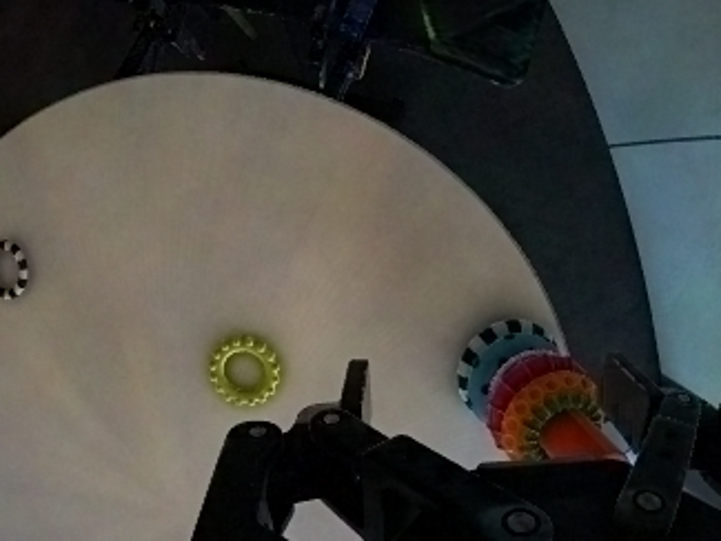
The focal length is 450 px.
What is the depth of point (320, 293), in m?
0.40
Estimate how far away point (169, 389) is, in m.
0.41
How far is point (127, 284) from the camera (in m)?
0.37
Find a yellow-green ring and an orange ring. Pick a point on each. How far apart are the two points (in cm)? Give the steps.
Yellow-green ring: pixel (216, 364), depth ≈ 39.4 cm
Orange ring: pixel (524, 409), depth ≈ 31.4 cm
Offset in the image plane ≈ 25.7 cm
Depth offset = 39.4 - 31.4 = 8.0 cm
Distance = √(offset in the image plane² + depth offset²) = √(25.7² + 8.0²) = 26.9 cm
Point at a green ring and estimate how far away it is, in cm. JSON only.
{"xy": [542, 415], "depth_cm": 30.7}
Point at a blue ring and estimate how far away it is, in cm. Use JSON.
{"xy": [482, 380], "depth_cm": 38.2}
